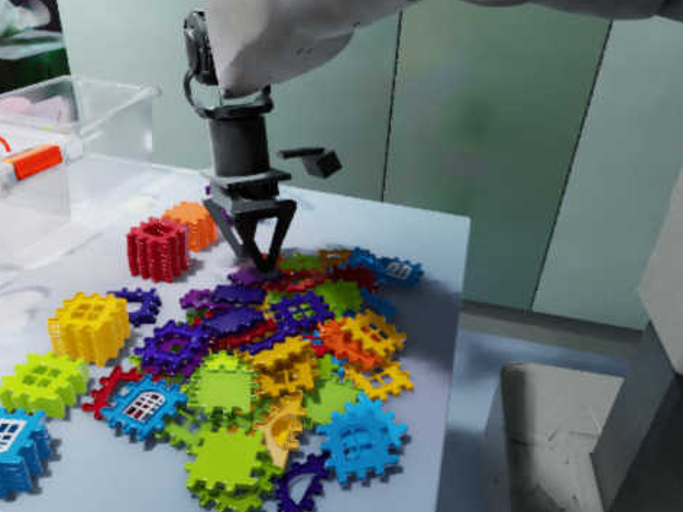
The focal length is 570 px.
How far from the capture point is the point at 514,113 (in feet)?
3.802

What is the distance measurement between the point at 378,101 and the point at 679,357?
0.816 m

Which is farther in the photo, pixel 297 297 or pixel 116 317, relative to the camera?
pixel 297 297

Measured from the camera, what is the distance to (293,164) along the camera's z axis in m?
1.331

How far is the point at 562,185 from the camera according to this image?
3.958ft

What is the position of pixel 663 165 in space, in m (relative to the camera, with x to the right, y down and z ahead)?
(0.650, -0.183, 1.139)

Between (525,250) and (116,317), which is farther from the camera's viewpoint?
(525,250)

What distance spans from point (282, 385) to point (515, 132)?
89.8cm

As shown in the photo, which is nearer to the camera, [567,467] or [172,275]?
[172,275]

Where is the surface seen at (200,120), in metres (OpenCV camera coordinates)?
(-0.330, -0.316, 1.333)

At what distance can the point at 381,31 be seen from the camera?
1144 millimetres

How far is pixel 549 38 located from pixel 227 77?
820mm

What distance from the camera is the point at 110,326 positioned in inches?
19.58

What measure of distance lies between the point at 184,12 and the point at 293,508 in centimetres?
112.5

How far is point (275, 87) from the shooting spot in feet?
4.106

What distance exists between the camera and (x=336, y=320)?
1.801 ft

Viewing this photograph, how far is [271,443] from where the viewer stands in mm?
427

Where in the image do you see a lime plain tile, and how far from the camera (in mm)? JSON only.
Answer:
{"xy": [229, 459], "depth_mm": 405}

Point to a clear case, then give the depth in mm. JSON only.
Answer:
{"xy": [23, 200], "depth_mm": 635}
